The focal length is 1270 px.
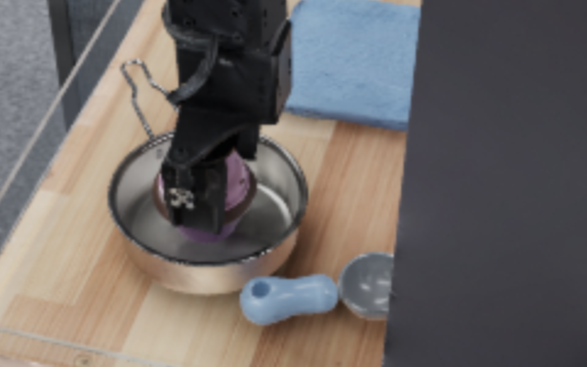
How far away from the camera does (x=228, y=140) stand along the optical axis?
1.888 ft

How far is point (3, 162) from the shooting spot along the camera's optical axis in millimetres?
1546

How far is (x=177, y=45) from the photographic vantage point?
55.5 centimetres

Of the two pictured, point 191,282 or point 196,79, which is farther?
point 191,282

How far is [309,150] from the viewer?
70.0 centimetres

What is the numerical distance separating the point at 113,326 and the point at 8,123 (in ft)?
3.382

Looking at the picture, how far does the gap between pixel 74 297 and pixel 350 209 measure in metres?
0.150

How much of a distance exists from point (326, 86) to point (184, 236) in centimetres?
13.8

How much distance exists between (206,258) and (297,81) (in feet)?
0.445

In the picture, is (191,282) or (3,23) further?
(3,23)

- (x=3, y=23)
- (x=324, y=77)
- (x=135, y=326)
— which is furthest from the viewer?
(x=3, y=23)

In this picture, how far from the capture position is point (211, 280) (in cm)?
61.4

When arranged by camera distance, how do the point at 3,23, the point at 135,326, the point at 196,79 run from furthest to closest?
the point at 3,23, the point at 135,326, the point at 196,79

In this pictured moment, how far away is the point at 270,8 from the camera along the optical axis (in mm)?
531

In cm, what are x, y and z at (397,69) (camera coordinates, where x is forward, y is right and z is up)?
(73.7, 6.1, 6.6)

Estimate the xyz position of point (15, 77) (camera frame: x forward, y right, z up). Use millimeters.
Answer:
(1659, -360, 138)

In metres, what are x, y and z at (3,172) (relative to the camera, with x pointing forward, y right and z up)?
(1.534, -0.347, 0.013)

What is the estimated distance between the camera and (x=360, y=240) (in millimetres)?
653

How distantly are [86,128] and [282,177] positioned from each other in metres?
0.122

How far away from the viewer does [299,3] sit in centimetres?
78.7

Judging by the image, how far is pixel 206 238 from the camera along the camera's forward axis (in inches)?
24.94

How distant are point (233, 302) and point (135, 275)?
52 mm

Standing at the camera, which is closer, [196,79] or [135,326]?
[196,79]
